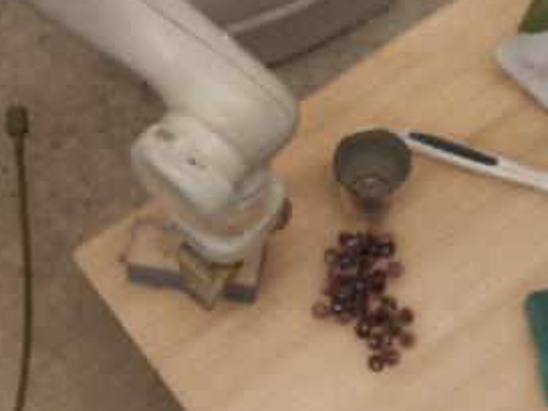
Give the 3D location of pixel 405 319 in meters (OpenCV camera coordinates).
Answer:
(0.129, 0.112, 1.307)

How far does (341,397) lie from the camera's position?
1.30 metres

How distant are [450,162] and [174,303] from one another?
1.039 feet

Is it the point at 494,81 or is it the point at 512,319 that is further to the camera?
the point at 494,81

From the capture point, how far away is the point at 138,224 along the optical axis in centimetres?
133.4

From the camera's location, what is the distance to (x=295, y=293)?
133.8 cm

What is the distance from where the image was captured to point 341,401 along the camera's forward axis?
1.29m

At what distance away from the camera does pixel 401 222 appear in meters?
1.36

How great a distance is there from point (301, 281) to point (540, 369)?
0.832 ft

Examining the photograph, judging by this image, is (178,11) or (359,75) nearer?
(178,11)

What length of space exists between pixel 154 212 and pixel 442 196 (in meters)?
0.29

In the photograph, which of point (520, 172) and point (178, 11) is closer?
point (178, 11)

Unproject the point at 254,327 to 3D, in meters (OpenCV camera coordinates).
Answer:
(-0.019, 0.120, 1.327)

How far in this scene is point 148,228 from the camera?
133.2 centimetres

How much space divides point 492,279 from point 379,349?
136mm

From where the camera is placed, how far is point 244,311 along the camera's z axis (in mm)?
1333

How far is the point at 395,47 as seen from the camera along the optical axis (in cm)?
143.3
